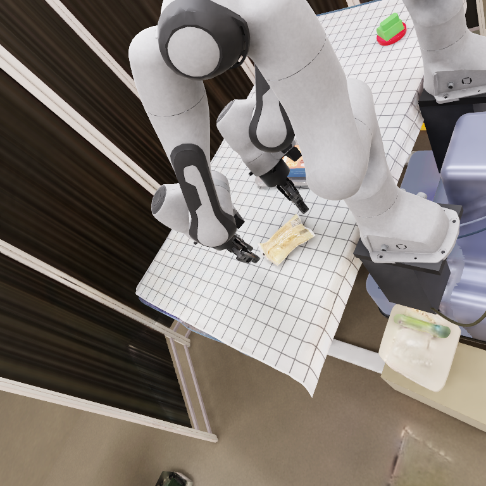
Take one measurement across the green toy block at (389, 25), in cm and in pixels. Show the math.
True size ~ 6.2 cm
Edge pixels: (384, 19), (395, 34)
Size in the image = sqrt((395 - 384)**2 + (34 - 19)**2) = 19 px
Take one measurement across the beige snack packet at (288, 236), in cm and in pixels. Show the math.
True size ~ 14.4 cm
Edge pixels: (264, 257), (303, 225)
Size in the image = sqrt((303 - 264)**2 + (257 - 225)**2) = 50 px
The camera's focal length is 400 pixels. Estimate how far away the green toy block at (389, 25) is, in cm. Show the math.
Distance = focal length * true size / size in the image = 400 * 6.2 / 19 = 130.5 cm
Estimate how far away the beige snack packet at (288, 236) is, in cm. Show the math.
Distance = focal length * true size / size in the image = 400 * 14.4 / 50 = 115.2 cm
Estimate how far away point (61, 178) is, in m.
1.500
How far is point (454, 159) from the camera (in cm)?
95.4
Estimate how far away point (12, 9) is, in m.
1.406
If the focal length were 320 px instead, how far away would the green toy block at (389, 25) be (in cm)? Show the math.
Distance = focal length * true size / size in the image = 320 * 6.2 / 19 = 104.4 cm
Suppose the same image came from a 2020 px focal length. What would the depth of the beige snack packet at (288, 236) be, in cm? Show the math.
Distance = focal length * true size / size in the image = 2020 * 14.4 / 50 = 581.8 cm
